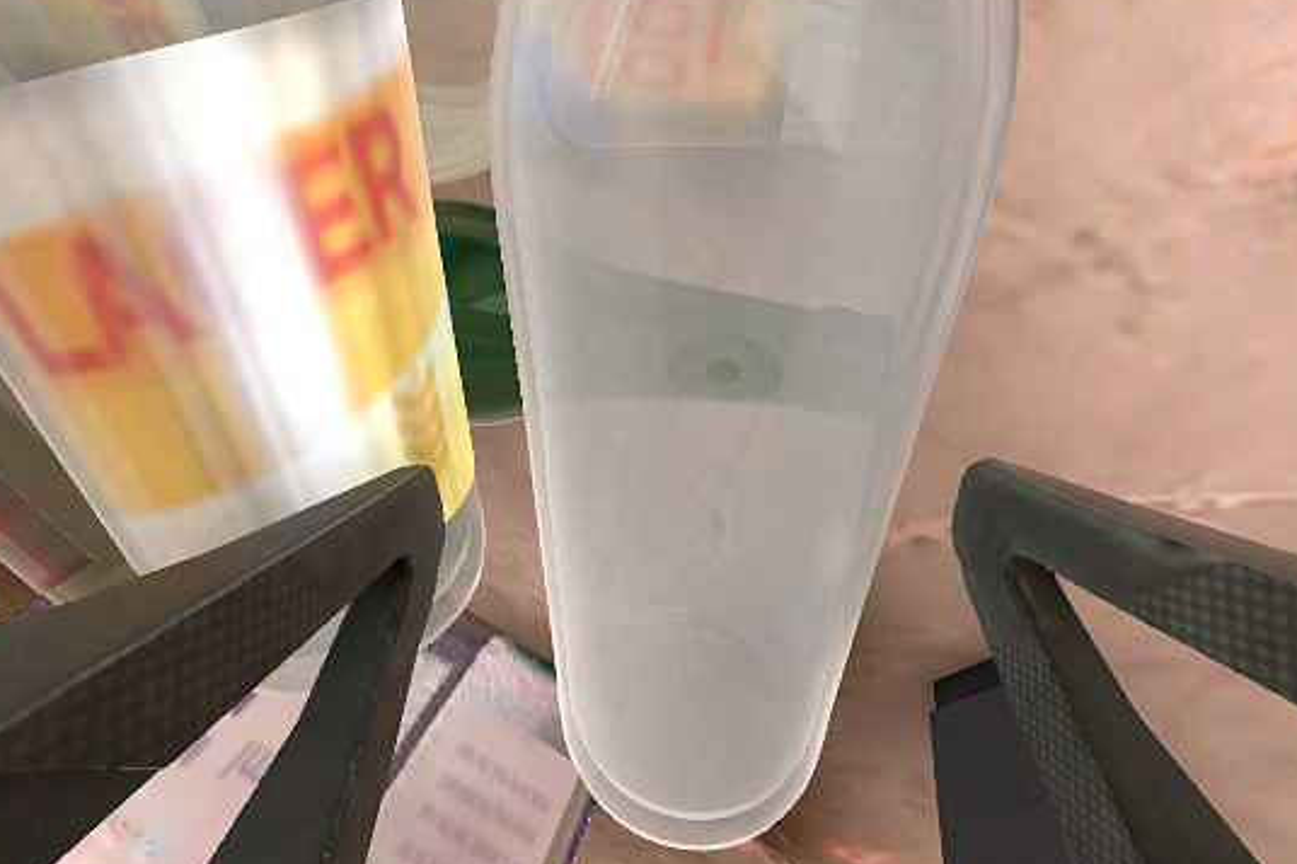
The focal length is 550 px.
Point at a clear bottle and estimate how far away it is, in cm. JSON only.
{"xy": [852, 93], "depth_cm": 5.0}
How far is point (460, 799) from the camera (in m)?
0.268
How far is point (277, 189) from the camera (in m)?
0.075
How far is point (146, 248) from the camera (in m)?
0.070
